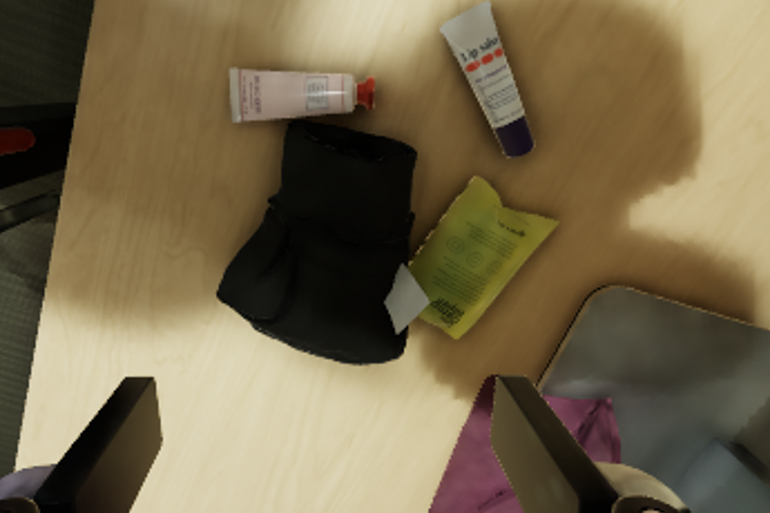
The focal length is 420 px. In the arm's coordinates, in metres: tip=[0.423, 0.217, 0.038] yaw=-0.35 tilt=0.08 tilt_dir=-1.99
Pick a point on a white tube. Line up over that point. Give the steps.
White tube: at (483, 47)
Going straight down, the gripper lands at: (327, 239)
Gap right in the image ≈ 0.082 m
Gap up in the image ≈ 0.100 m
Image right, in the arm's axes = (cos(yaw), sin(yaw)) = (cos(-0.35), sin(-0.35)) = (0.939, -0.343)
Image up, in the arm's axes = (-sin(yaw), cos(yaw)) = (0.343, 0.939)
Move = gap right × image right + gap up × image up = 0.082 × (0.939, -0.343) + 0.100 × (0.343, 0.939) = (0.111, 0.066) m
Target = tip + move = (0.423, 0.217) + (0.111, 0.066) = (0.534, 0.283) m
Distance to move = √(0.111² + 0.066²) = 0.129 m
Already lined up (within 0.02 m)? 0.129 ≥ 0.02, so no
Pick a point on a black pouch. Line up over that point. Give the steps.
Black pouch: at (309, 248)
Going straight down, the gripper lands at: (327, 239)
Gap right in the image ≈ -0.011 m
Gap up in the image ≈ -0.005 m
Image right, in the arm's axes = (cos(yaw), sin(yaw)) = (cos(-0.35), sin(-0.35)) = (0.939, -0.343)
Image up, in the arm's axes = (-sin(yaw), cos(yaw)) = (0.343, 0.939)
Move = gap right × image right + gap up × image up = -0.011 × (0.939, -0.343) + (-0.005) × (0.343, 0.939) = (-0.012, -0.001) m
Target = tip + move = (0.423, 0.217) + (-0.012, -0.001) = (0.411, 0.216) m
Distance to move = √((-0.012)² + (-0.001)²) = 0.012 m
Already lined up (within 0.02 m)? 0.012 < 0.02, so yes
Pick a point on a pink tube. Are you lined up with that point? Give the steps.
Pink tube: at (333, 92)
Going straight down, the gripper lands at: (327, 239)
Gap right in the image ≈ 0.003 m
Gap up in the image ≈ 0.078 m
Image right, in the arm's axes = (cos(yaw), sin(yaw)) = (cos(-0.35), sin(-0.35)) = (0.939, -0.343)
Image up, in the arm's axes = (-sin(yaw), cos(yaw)) = (0.343, 0.939)
Move = gap right × image right + gap up × image up = 0.003 × (0.939, -0.343) + 0.078 × (0.343, 0.939) = (0.030, 0.072) m
Target = tip + move = (0.423, 0.217) + (0.030, 0.072) = (0.453, 0.289) m
Distance to move = √(0.030² + 0.072²) = 0.078 m
Lined up (within 0.02 m)? 0.078 ≥ 0.02, so no
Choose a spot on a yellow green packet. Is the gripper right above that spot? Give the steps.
Yellow green packet: at (485, 246)
Going straight down, the gripper lands at: (327, 239)
Gap right in the image ≈ 0.094 m
Gap up in the image ≈ -0.009 m
Image right, in the arm's axes = (cos(yaw), sin(yaw)) = (cos(-0.35), sin(-0.35)) = (0.939, -0.343)
Image up, in the arm's axes = (-sin(yaw), cos(yaw)) = (0.343, 0.939)
Move = gap right × image right + gap up × image up = 0.094 × (0.939, -0.343) + (-0.009) × (0.343, 0.939) = (0.085, -0.041) m
Target = tip + move = (0.423, 0.217) + (0.085, -0.041) = (0.508, 0.176) m
Distance to move = √(0.085² + (-0.041)²) = 0.094 m
Lined up (within 0.02 m)? 0.094 ≥ 0.02, so no
